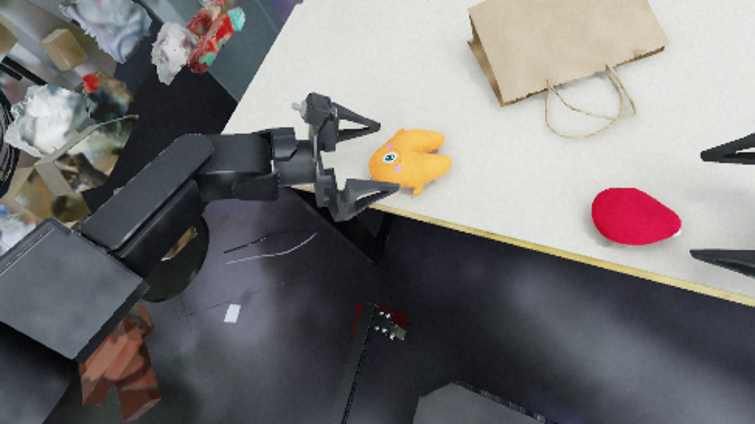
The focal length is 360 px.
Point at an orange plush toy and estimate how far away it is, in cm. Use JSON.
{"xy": [406, 149], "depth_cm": 49.0}
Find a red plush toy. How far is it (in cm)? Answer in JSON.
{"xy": [611, 219], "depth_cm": 38.0}
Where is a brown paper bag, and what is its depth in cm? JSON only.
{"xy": [563, 6], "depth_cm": 49.0}
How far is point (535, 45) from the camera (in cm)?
49.4
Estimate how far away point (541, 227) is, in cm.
43.0
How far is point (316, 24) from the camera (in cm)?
75.4
